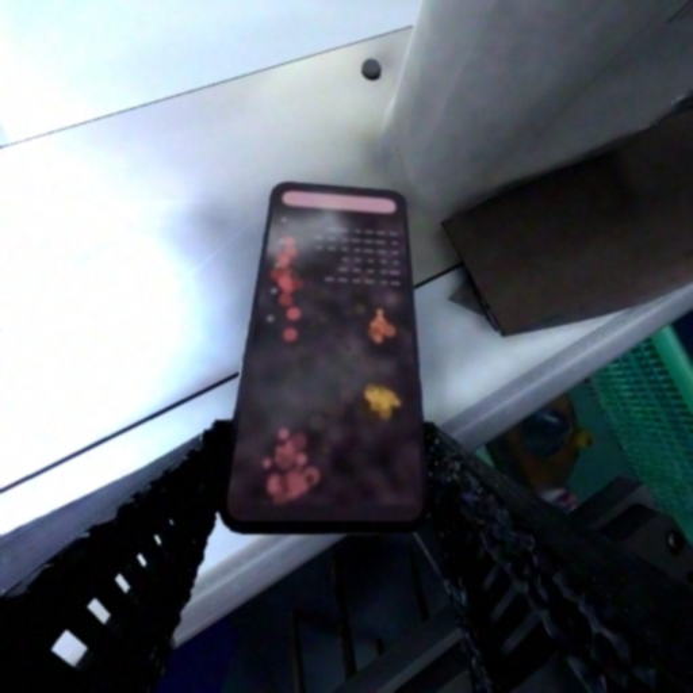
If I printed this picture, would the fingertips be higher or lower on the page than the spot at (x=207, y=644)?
The fingertips are higher in the picture.

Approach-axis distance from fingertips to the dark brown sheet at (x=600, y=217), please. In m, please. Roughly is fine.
Approx. 0.10 meters.

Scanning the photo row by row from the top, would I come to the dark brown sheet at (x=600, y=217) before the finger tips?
Yes.

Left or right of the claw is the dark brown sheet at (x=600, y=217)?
Right, judging by the image.

